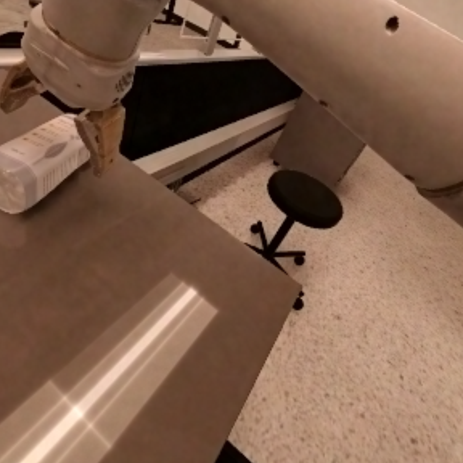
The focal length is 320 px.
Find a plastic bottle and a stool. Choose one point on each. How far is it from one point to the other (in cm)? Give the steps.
Plastic bottle: at (12, 169), depth: about 31.6 cm
Stool: at (306, 209), depth: about 121.6 cm
Difference in the image plane: about 53.3 cm
Depth difference = 121.6 - 31.6 = 90.0 cm
Straight-line distance = sqrt(difference in the image plane^2 + depth difference^2) = sqrt(53.3^2 + 90.0^2) = 104.6 cm
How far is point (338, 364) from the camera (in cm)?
133.8
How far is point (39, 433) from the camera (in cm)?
21.7
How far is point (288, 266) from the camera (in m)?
1.70
